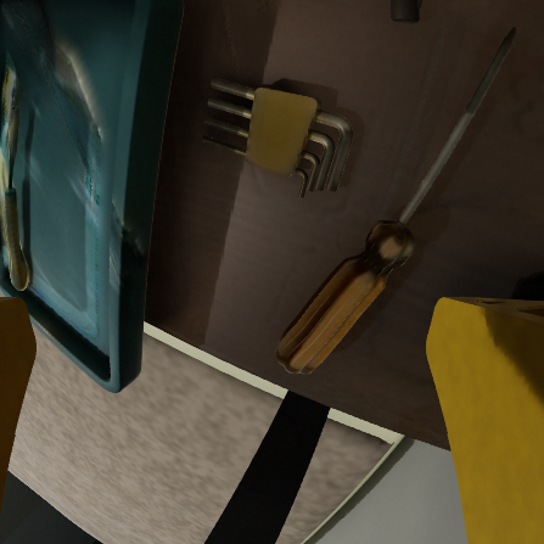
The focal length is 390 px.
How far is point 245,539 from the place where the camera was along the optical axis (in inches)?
8.66

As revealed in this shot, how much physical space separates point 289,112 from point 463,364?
0.328 ft

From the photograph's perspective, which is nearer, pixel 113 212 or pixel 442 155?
pixel 442 155

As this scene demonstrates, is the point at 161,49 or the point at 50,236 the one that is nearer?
the point at 161,49

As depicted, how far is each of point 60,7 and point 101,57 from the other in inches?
1.57

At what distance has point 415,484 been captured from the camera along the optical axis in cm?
40.8

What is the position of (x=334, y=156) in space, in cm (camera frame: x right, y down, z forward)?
(2.3, -4.1, 13.5)

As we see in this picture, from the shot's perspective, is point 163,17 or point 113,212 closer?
point 163,17

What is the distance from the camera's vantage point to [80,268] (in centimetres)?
18.2

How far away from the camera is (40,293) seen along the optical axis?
21.8 cm

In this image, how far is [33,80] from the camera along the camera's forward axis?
14.8 centimetres

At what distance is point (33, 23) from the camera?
0.440ft

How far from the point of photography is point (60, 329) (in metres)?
0.212

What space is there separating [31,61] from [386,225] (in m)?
0.176

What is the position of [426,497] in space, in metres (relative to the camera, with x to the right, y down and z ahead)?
(0.173, 0.245, 0.360)

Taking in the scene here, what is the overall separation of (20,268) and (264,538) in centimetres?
23.7

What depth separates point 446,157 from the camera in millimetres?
114
